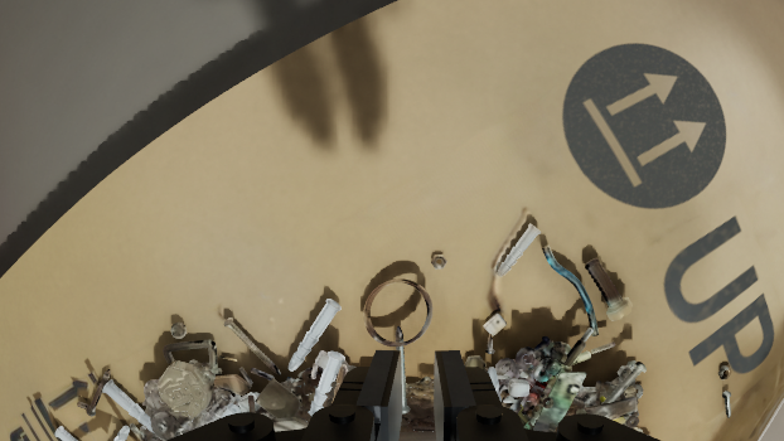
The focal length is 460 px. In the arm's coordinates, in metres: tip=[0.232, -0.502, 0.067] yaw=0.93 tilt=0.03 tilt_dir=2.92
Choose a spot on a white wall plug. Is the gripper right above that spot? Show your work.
White wall plug: pixel (338, 357)
Where the gripper would land: (421, 320)
Gap right in the picture ≈ -0.036 m
Gap up in the picture ≈ -0.016 m
Picture right, in the arm's axes = (cos(yaw), sin(yaw)) = (cos(0.93), sin(0.93)) = (0.598, 0.802)
Picture up, in the arm's axes = (-sin(yaw), cos(yaw)) = (-0.802, 0.598)
Move = gap right × picture right + gap up × picture up = -0.036 × (0.598, 0.802) + (-0.016) × (-0.802, 0.598) = (-0.009, -0.038) m
Target = tip + move = (0.232, -0.502) + (-0.009, -0.038) = (0.223, -0.540) m
Distance to move = √((-0.009)² + (-0.038)²) = 0.039 m
Lined up (within 0.02 m)? 0.039 ≥ 0.02, so no
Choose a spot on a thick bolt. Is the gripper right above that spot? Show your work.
Thick bolt: pixel (622, 304)
Where the gripper would land: (421, 320)
Gap right in the picture ≈ 0.086 m
Gap up in the picture ≈ 0.009 m
Picture right, in the arm's axes = (cos(yaw), sin(yaw)) = (cos(0.93), sin(0.93)) = (0.598, 0.802)
Picture up, in the arm's axes = (-sin(yaw), cos(yaw)) = (-0.802, 0.598)
Move = gap right × picture right + gap up × picture up = 0.086 × (0.598, 0.802) + 0.009 × (-0.802, 0.598) = (0.044, 0.074) m
Target = tip + move = (0.232, -0.502) + (0.044, 0.074) = (0.276, -0.428) m
Distance to move = √(0.044² + 0.074²) = 0.086 m
Lined up (within 0.02 m)? 0.086 ≥ 0.02, so no
